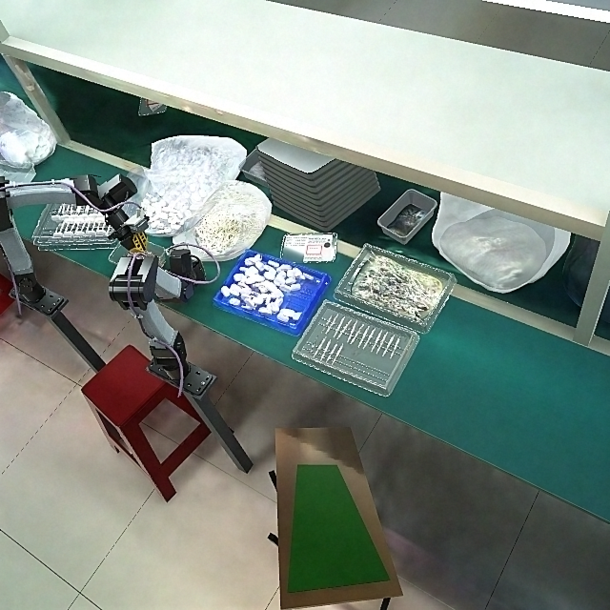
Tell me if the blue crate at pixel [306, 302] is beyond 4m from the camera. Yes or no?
No
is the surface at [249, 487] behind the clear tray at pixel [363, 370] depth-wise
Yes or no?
Yes
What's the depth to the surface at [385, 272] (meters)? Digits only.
1.98
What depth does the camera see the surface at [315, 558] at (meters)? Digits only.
1.86
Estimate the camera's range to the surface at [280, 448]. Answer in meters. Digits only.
2.07
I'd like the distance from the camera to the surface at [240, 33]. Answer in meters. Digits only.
2.02
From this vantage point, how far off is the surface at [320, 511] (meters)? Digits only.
1.93
